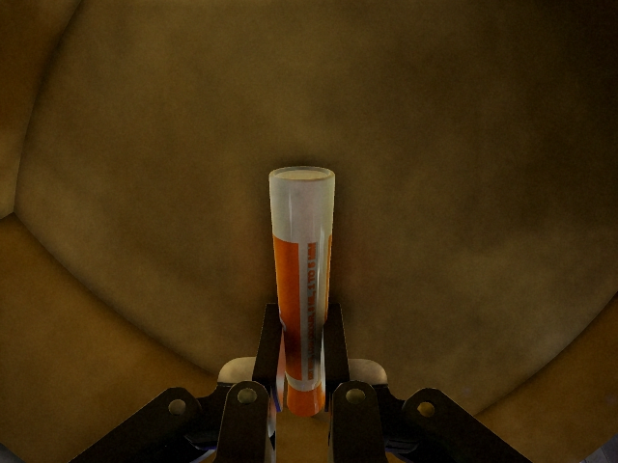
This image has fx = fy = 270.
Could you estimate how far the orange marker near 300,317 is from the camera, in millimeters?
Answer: 85 millimeters
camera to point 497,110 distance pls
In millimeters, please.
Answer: 73 millimeters
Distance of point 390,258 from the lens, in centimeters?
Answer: 10 centimeters
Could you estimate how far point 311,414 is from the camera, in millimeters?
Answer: 114 millimeters
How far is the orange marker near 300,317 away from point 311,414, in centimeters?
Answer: 7 centimeters
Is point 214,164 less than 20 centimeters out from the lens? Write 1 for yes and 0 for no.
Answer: 1
